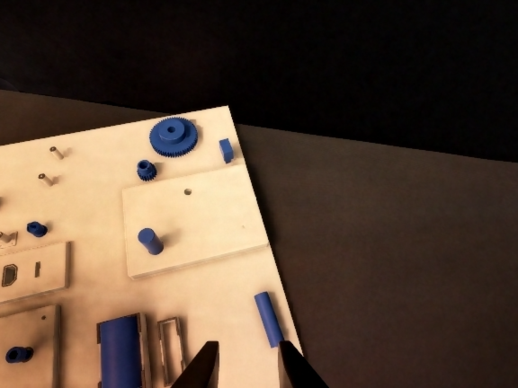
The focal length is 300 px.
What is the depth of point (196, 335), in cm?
28.9
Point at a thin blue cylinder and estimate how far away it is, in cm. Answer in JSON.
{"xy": [259, 299], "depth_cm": 29.2}
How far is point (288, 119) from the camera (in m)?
1.037
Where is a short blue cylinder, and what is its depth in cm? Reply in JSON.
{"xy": [156, 246], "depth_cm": 29.7}
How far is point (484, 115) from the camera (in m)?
0.883
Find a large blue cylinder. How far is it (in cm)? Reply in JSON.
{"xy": [125, 336], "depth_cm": 26.0}
